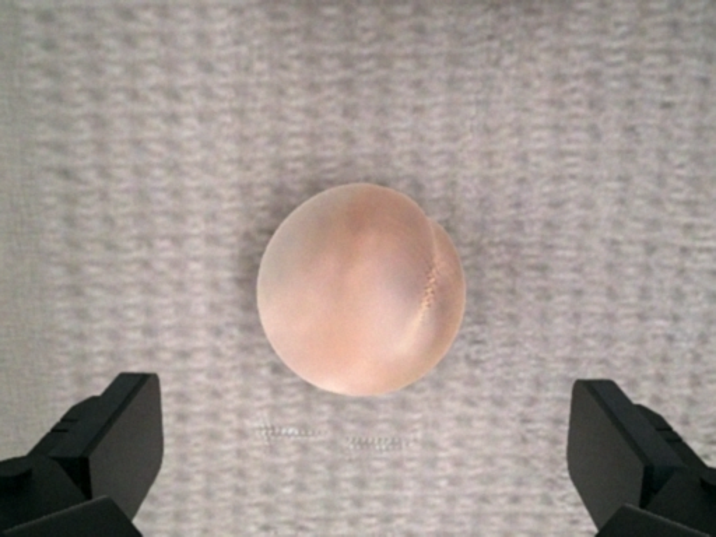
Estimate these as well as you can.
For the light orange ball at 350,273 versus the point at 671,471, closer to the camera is the point at 671,471.
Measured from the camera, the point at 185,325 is 24.5 centimeters away.
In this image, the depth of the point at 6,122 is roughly 22.8 centimeters.
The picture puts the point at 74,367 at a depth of 24.9 centimeters.
